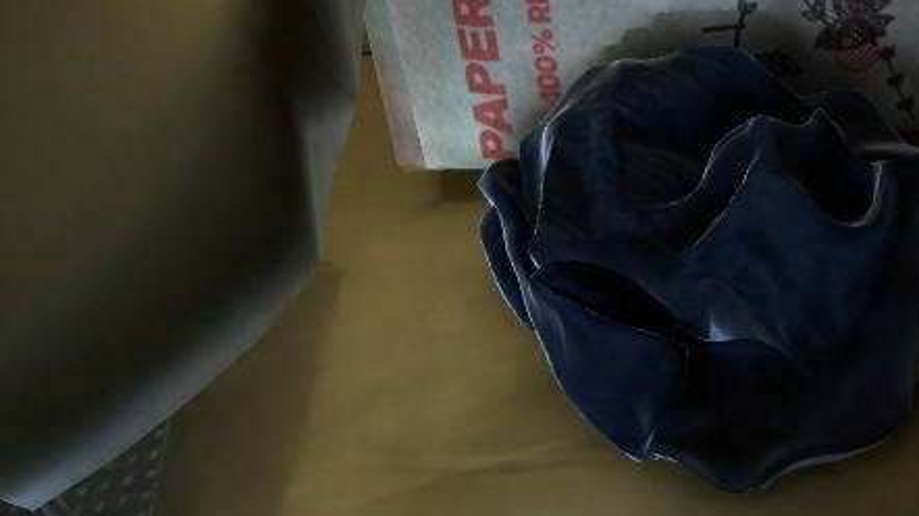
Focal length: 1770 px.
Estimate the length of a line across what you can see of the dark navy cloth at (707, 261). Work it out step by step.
True size: about 19.9 cm
Opposite edges: (621, 451), (787, 89)
Size in the image = sqrt((787 - 621)^2 + (451 - 89)^2) = 398 px
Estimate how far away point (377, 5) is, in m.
0.936
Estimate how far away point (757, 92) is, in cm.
86.5
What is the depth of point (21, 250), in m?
0.317
